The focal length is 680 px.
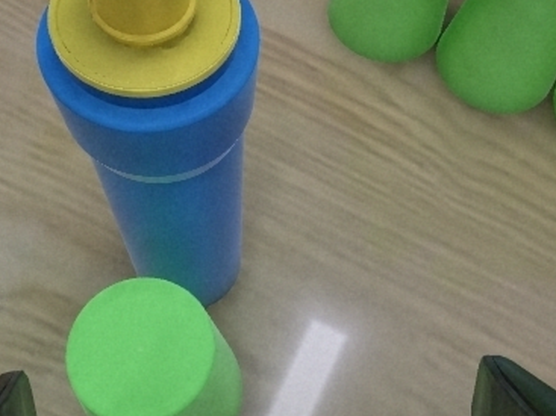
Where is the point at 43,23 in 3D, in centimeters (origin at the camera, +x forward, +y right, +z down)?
(15.4, -5.5, -4.3)

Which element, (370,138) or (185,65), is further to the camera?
(370,138)

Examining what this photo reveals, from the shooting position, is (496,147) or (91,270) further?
(496,147)

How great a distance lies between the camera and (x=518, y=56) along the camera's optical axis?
30.1 centimetres

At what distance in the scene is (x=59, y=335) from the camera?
0.281m

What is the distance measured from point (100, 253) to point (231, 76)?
0.546 feet

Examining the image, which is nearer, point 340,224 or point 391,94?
point 340,224

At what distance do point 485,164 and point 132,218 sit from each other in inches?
7.47

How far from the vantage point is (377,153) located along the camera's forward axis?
0.324m

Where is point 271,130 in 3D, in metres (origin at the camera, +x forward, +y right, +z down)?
(0.325, -0.003, -0.037)

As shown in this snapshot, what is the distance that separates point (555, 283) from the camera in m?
0.303

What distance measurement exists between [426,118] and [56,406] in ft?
0.695

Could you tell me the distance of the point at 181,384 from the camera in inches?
7.64

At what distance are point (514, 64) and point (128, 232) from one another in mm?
193

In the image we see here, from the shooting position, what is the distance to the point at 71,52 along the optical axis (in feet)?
0.468

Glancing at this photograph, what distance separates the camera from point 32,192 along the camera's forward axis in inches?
12.00

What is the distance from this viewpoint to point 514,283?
0.302 metres
